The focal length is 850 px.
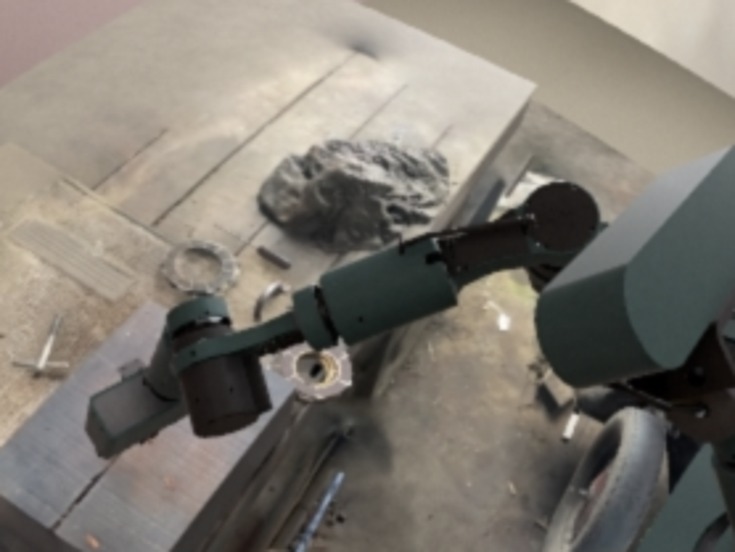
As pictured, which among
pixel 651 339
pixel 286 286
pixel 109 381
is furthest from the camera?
pixel 286 286

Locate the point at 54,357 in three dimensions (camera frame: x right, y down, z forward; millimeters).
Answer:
(-420, 102, 1078)

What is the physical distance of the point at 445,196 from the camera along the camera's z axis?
4.852ft

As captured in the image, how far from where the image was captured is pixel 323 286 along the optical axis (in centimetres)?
61.9

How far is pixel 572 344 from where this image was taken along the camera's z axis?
0.941 feet

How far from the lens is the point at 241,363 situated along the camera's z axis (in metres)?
0.641

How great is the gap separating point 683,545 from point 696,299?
172 mm

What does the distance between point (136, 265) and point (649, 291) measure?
1.041 m

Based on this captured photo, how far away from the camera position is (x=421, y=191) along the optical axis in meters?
1.458

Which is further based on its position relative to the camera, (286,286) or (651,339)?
(286,286)

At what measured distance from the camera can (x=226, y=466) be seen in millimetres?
913

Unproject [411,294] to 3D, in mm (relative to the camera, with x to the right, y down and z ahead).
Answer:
(31, 13, 606)

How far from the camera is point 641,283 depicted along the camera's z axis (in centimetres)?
27.6

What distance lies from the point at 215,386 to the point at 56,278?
0.658 m

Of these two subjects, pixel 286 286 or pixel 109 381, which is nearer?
pixel 109 381

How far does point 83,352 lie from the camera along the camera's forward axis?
1.094 meters

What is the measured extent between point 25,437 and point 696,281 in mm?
795

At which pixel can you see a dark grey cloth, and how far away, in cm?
[305, 207], 133.0 cm
